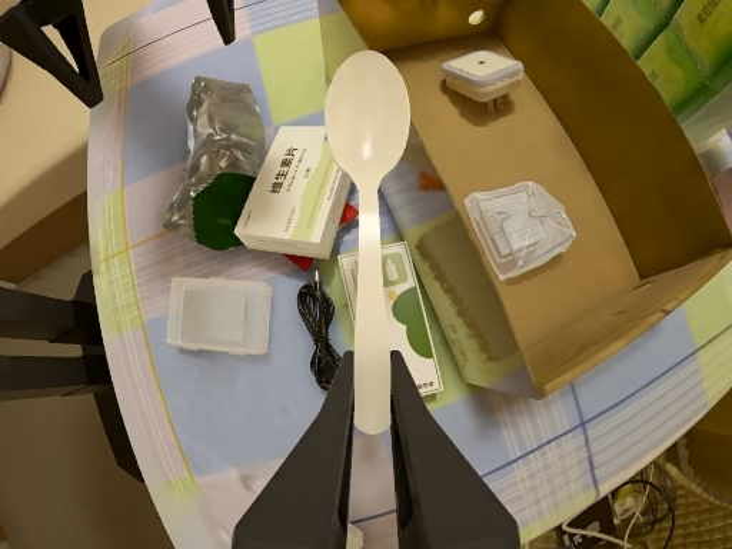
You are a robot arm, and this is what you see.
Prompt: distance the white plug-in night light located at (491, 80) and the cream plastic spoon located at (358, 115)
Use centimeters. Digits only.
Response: 19.3

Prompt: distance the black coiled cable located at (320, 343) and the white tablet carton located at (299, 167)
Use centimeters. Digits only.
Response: 13.7

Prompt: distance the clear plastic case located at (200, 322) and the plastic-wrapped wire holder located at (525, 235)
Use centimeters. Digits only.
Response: 26.4

